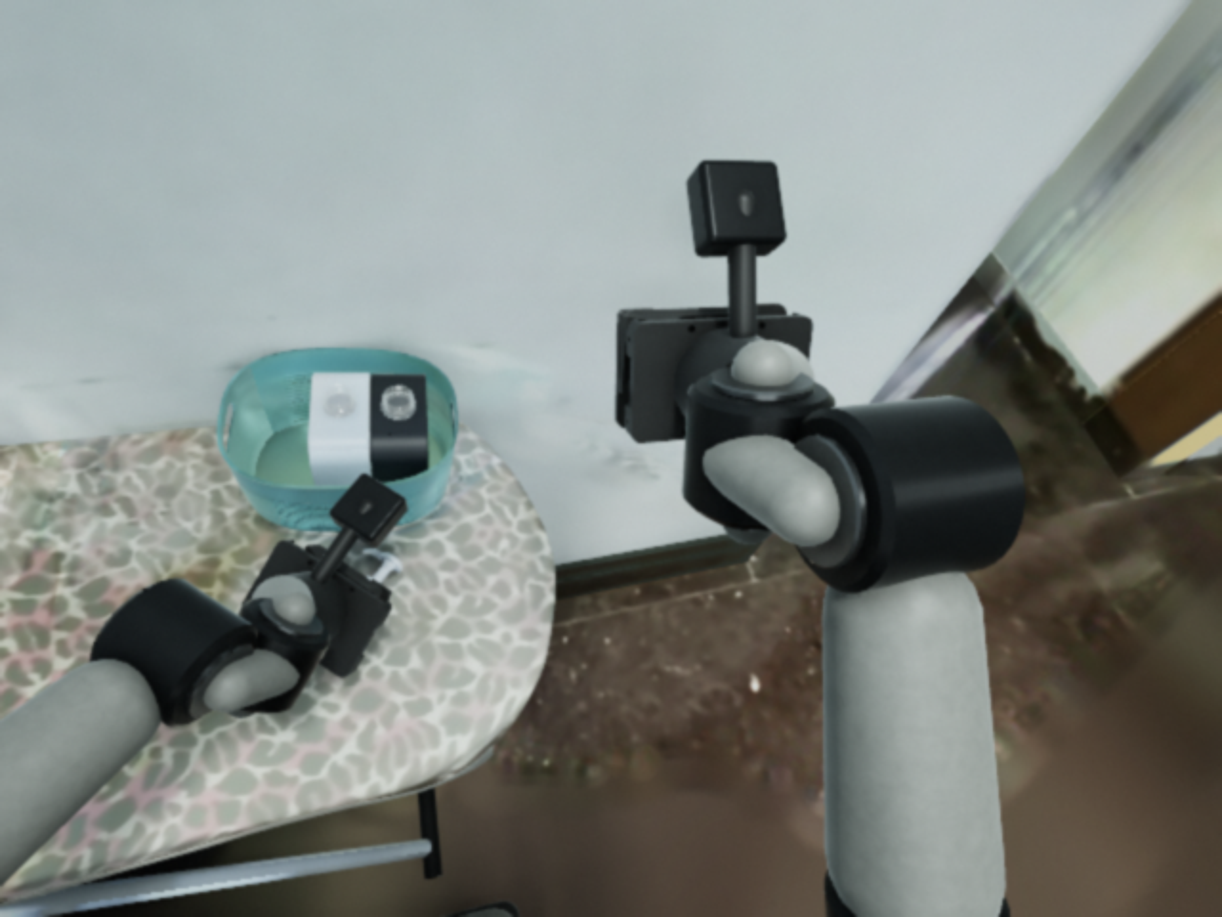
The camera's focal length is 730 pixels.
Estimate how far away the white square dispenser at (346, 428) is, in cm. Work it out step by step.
Actual span ~ 5.0 cm
Endpoints: (309, 429), (370, 428)
Apparent span = sqrt((370 - 309)**2 + (429 - 428)**2) = 61 px
Depth = focal length * actual span / apparent span = 730 * 5.0 / 61 = 59.8 cm
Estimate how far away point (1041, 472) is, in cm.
181.0
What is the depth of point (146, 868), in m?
1.06
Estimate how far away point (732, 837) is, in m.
1.23
